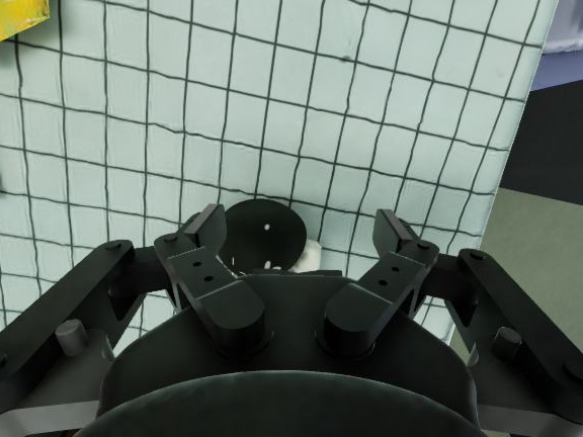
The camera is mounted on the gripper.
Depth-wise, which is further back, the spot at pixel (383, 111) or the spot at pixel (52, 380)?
spot at pixel (383, 111)
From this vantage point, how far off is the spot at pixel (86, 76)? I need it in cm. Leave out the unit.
25
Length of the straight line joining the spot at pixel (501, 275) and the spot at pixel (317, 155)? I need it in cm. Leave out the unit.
20
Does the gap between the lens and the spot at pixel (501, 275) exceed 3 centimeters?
yep
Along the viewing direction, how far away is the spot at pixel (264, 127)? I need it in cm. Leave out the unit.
26
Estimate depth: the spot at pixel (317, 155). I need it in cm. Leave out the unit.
26
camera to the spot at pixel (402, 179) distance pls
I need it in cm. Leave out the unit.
26
